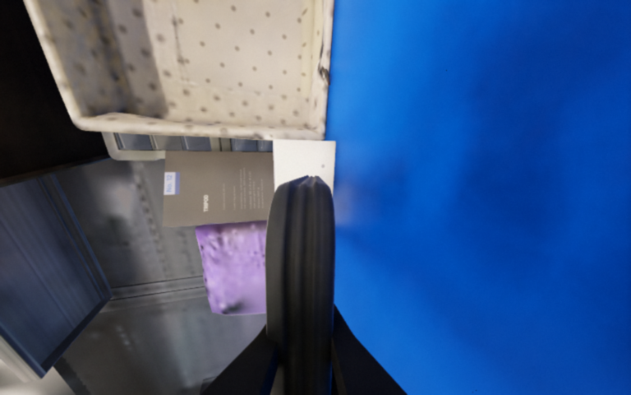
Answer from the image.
Depth of the grey box seen at column 241, row 179 from the viewer (centimeters)? Spell it out.
Thirty-five centimetres
What distance is the dark grey case seen at column 305, row 205 from the camera at (centimeters)? Spell it out.
Six centimetres
As seen in the photo, which lies farther from the camera: the spot at pixel column 41, row 103 or the spot at pixel column 158, row 127?
The spot at pixel column 41, row 103
As seen in the photo, which lies farther from the camera: the spot at pixel column 251, row 276 or the spot at pixel column 222, row 206?
The spot at pixel column 251, row 276
Depth-wise, which is further back, the spot at pixel column 260, row 200 or the spot at pixel column 349, row 360?
The spot at pixel column 260, row 200
What's the camera depth reading for the spot at pixel column 242, row 261 (centimeters)? Spell it out.
Thirty-eight centimetres
